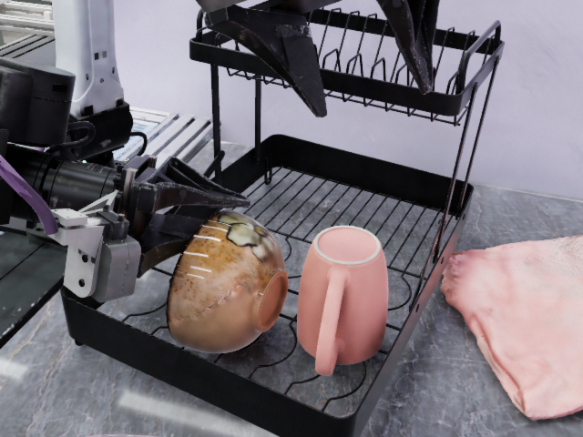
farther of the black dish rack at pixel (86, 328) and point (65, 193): black dish rack at pixel (86, 328)
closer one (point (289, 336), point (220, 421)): point (220, 421)
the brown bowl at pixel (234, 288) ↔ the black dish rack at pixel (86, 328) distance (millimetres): 146
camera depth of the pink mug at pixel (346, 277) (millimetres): 486
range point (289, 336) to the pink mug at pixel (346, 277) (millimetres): 139
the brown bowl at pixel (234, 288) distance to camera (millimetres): 482
